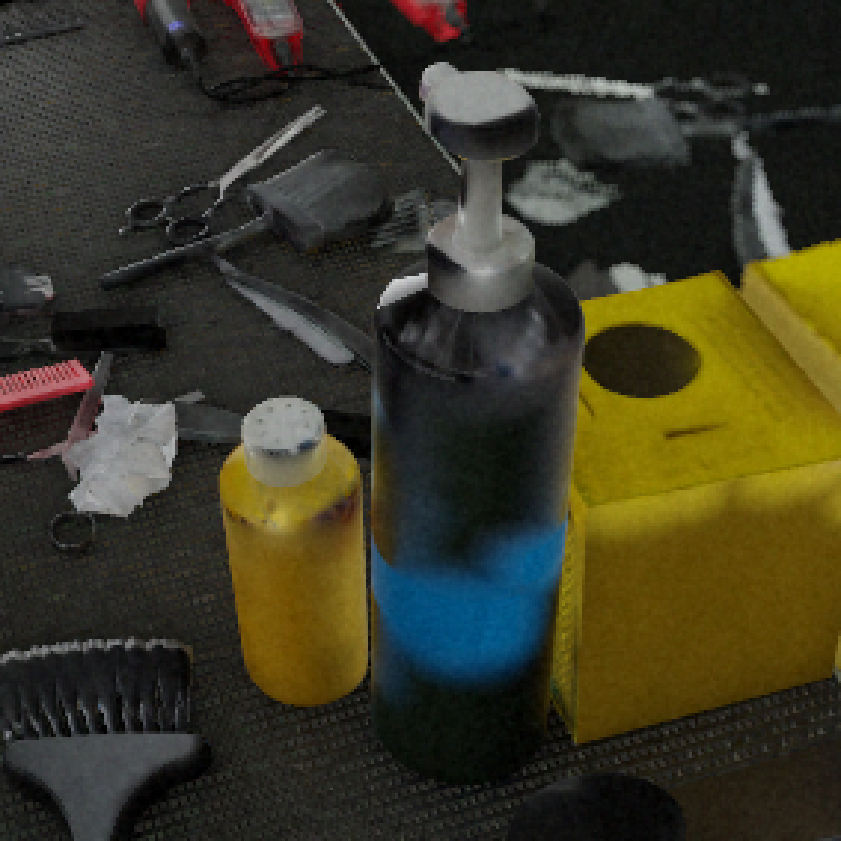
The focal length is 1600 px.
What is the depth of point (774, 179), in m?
0.641
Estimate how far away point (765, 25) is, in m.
0.621
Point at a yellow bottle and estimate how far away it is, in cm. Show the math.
Location: (283, 589)
Edge pixels: (232, 580), (365, 566)
Size in the image = √((365 - 232)² + (580 - 566)²) = 134 px
Physical size ≈ 5.5 cm
Distance = focal length × physical size / size in the image = 1600 × 5.5 / 134 = 65.7 cm
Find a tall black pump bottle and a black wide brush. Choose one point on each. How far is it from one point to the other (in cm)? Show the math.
Tall black pump bottle: at (509, 459), depth ≈ 53.6 cm
Black wide brush: at (60, 768), depth ≈ 66.3 cm
Difference in the image plane ≈ 21.0 cm
Depth difference = 66.3 - 53.6 = 12.7 cm
Total distance = √(difference in the image plane² + depth difference²) = √(21.0² + 12.7²) = 24.5 cm
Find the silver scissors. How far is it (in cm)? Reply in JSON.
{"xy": [102, 375], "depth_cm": 87.6}
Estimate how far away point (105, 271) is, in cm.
96.0
